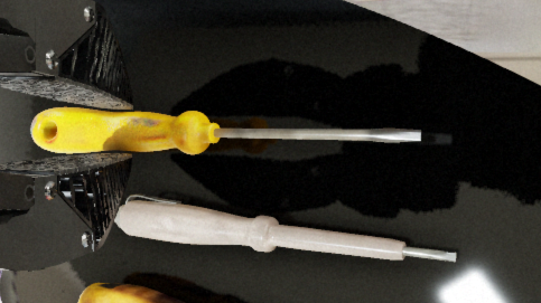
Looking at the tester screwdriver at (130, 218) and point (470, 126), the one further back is the tester screwdriver at (130, 218).
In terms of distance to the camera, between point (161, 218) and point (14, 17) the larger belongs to point (161, 218).
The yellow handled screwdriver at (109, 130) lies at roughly 18.6cm from the camera.
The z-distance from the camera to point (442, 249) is 14.9cm.
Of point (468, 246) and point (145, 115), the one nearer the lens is point (468, 246).
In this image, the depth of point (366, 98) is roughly 16.2cm.
